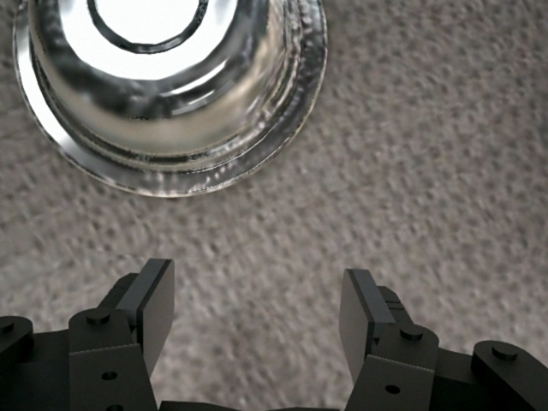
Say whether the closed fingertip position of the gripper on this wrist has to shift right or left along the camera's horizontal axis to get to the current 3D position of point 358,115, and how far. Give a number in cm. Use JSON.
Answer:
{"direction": "right", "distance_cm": 4.1}

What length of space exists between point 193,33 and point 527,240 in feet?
0.526

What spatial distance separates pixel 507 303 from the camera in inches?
8.61

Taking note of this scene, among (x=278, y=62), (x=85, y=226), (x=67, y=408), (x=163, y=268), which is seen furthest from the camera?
(x=85, y=226)

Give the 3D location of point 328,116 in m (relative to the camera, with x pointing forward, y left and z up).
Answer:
(0.219, -0.023, 0.038)

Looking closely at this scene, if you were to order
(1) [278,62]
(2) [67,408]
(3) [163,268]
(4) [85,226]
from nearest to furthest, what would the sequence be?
(2) [67,408], (3) [163,268], (1) [278,62], (4) [85,226]

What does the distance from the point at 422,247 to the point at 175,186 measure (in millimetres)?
108

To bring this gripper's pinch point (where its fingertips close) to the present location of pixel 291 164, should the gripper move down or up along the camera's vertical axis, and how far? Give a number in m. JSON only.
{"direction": "up", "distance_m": 0.045}

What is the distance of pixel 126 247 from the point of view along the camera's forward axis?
216 mm

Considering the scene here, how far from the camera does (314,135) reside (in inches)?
8.62

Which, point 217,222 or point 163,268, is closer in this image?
point 163,268

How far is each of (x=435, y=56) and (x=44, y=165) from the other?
0.173m

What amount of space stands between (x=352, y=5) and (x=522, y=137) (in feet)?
0.304

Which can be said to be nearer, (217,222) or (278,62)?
(278,62)

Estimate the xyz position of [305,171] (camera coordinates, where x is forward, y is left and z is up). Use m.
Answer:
(0.218, -0.013, 0.014)

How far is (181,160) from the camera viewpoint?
0.206m

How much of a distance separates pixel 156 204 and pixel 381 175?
9.6cm

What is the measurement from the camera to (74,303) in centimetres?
21.5

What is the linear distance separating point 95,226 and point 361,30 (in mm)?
141

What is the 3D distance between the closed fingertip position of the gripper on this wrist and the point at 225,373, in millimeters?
75

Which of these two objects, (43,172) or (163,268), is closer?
(163,268)

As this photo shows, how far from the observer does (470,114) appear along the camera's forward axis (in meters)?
0.221

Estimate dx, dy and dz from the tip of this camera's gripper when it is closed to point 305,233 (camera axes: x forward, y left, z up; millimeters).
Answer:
(63, -18, 16)

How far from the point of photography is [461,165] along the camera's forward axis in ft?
0.722

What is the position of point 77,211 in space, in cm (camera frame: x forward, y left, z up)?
(21.6, 8.3, -0.3)

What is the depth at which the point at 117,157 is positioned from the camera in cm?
20.9

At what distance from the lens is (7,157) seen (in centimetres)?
21.6
